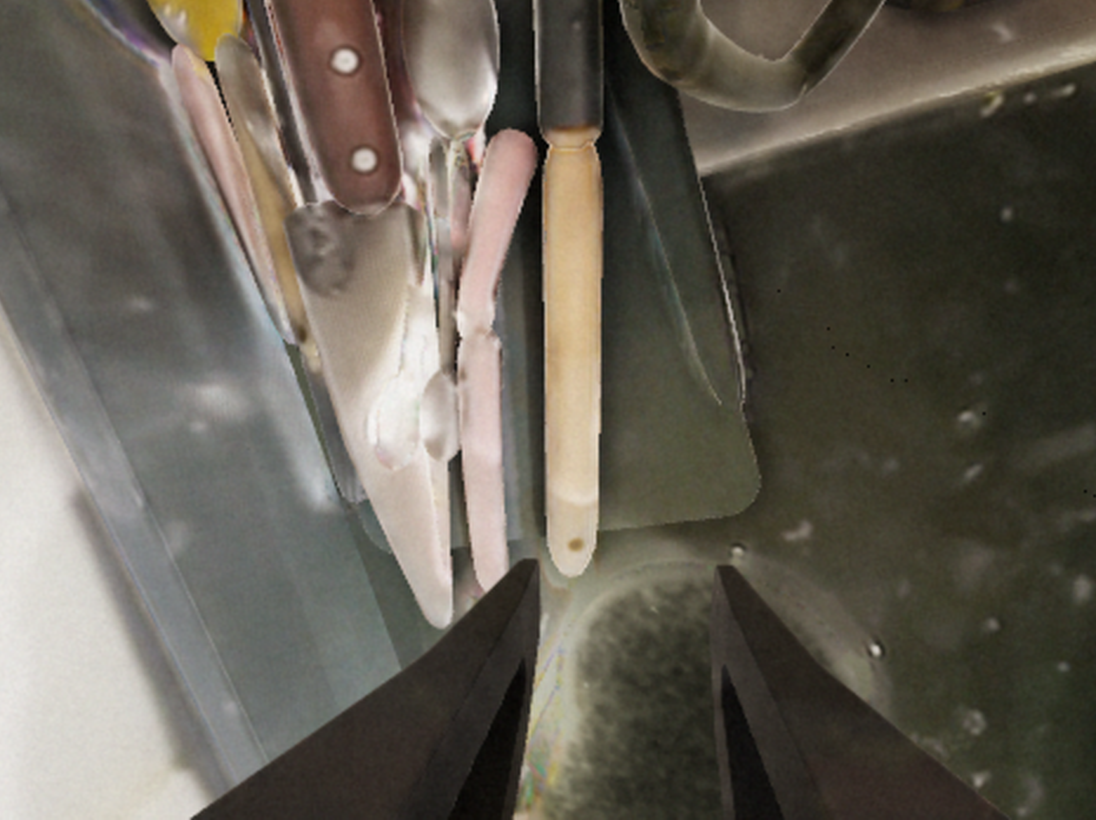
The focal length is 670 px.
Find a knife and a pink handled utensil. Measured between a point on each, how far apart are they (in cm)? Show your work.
Knife: pixel (359, 269), depth ≈ 22.1 cm
Pink handled utensil: pixel (491, 561), depth ≈ 25.1 cm
Offset in the image plane ≈ 11.2 cm
Depth offset = 25.1 - 22.1 = 3.0 cm
Total distance = sqrt(offset in the image plane^2 + depth offset^2) = sqrt(11.2^2 + 3.0^2) = 11.6 cm
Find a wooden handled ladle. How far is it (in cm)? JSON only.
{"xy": [571, 81], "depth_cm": 18.8}
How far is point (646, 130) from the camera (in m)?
0.20
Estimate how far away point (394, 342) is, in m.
0.23
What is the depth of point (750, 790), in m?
0.09
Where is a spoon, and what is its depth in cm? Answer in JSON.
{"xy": [458, 34], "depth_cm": 21.0}
